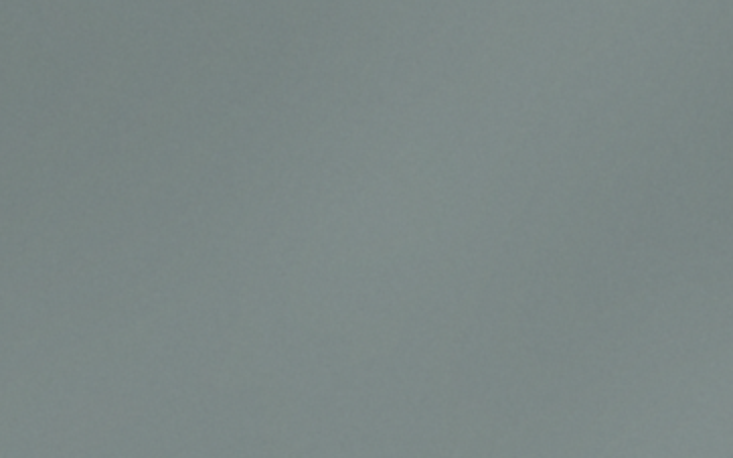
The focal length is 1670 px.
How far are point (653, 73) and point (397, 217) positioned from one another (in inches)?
4.92

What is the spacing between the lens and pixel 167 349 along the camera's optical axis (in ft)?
2.026

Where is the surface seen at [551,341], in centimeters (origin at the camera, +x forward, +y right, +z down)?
(74.8, 8.3, 5.1)

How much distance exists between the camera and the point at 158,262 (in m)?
0.591

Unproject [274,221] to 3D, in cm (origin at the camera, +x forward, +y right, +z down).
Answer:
(61.0, -3.3, -0.2)

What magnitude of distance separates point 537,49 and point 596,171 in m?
0.082

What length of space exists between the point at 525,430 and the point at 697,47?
8.01 inches

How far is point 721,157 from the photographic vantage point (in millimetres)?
738

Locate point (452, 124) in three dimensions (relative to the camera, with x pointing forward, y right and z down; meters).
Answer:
(0.631, 0.032, -0.039)

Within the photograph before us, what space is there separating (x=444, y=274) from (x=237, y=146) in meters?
0.134

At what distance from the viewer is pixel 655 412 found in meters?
0.834

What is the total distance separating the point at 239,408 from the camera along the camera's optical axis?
0.658 m

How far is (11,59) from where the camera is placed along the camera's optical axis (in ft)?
1.677

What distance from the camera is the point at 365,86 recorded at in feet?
1.954

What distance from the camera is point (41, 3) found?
506mm

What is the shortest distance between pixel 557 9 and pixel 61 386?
0.747ft

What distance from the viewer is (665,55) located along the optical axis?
2.217 ft

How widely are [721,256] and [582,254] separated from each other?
0.319 ft
